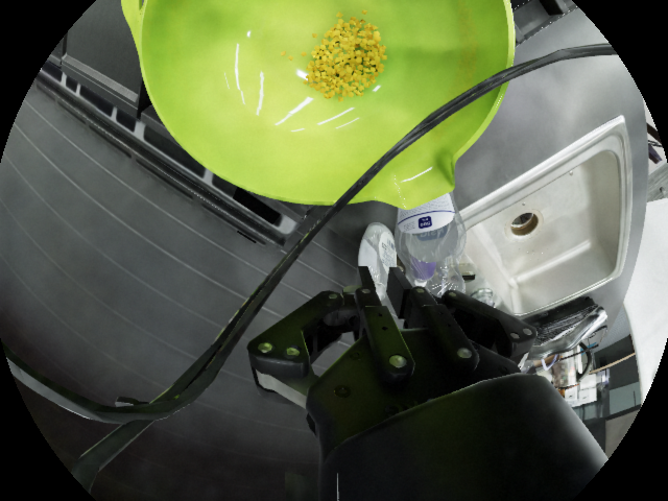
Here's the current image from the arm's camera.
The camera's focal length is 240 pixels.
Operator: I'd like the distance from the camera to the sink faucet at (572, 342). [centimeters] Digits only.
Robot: 24.8
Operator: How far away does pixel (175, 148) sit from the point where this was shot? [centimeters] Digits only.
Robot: 22.4
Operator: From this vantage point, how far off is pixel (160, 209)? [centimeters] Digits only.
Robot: 25.3
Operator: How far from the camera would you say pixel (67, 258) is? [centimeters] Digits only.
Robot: 14.8
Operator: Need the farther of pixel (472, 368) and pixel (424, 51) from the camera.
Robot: pixel (424, 51)
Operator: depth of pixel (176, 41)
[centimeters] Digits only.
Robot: 8.4
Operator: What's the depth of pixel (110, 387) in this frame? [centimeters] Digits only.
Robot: 13.7
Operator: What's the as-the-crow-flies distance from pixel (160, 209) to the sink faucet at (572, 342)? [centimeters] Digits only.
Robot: 69.5
